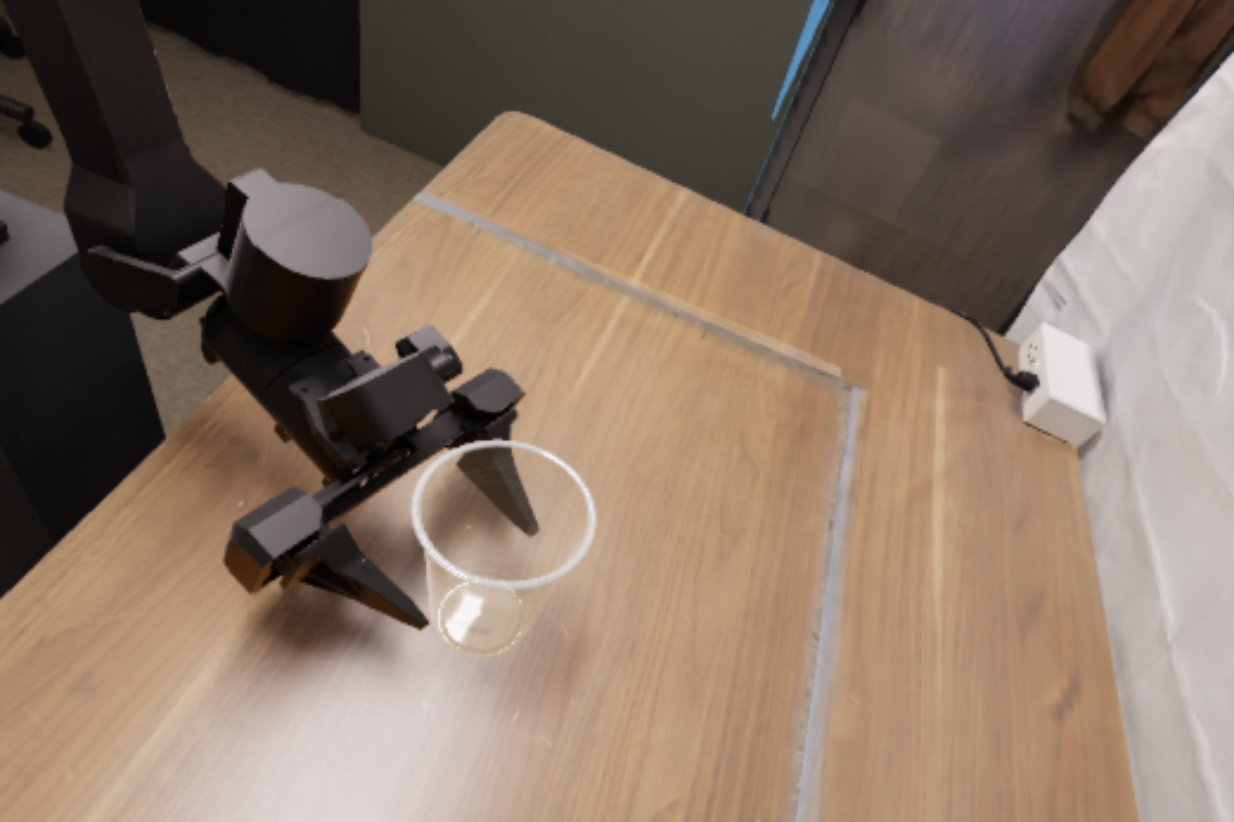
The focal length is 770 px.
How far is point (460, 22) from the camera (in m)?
1.908
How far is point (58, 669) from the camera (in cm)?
40.3
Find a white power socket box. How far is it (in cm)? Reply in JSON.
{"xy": [1045, 361], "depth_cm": 85.7}
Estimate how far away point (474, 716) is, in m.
0.460
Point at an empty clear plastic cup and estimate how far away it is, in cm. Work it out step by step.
Pixel: (526, 501)
Edges: (431, 611), (549, 452)
Apparent size = √((549 - 431)² + (611 - 452)²) = 198 px
Actual size ≈ 11.6 cm
Depth = focal length × actual size / apparent size = 770 × 11.6 / 198 = 45.1 cm
